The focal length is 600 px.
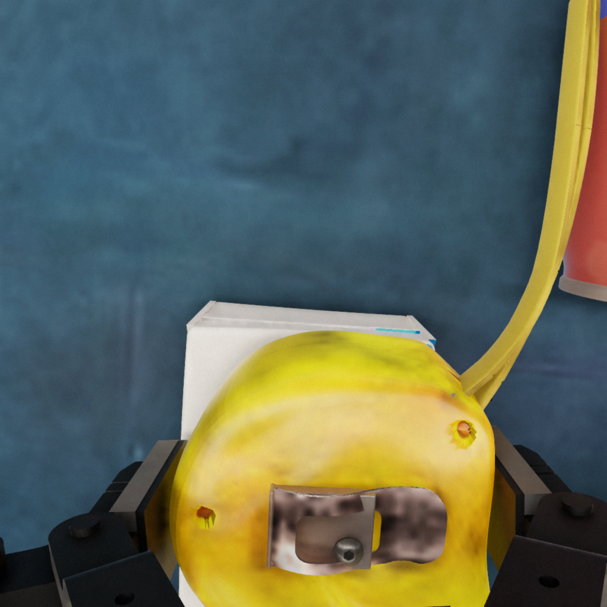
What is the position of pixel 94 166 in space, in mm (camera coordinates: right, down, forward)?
(-64, -42, 185)

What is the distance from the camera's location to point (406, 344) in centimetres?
13.6

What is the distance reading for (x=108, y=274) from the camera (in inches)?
7.48

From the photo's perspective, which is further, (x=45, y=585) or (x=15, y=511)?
(x=15, y=511)

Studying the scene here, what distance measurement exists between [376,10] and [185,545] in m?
0.15

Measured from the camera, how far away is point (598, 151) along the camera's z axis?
147 mm

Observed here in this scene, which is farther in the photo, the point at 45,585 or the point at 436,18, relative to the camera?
the point at 436,18

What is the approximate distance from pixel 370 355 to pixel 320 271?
67mm

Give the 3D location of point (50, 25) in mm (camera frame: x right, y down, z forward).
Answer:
(-75, -82, 178)

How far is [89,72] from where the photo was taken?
0.18m

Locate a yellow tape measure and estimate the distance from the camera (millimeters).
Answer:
[358,507], 114 millimeters

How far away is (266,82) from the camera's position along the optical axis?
0.18 metres

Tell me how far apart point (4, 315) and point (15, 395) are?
0.03 metres

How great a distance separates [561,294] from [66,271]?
6.16 inches

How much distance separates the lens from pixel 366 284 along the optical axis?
7.46 inches

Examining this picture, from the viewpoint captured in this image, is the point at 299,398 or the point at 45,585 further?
the point at 299,398

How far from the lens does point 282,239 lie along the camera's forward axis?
7.38 inches

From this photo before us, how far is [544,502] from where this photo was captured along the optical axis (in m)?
0.10
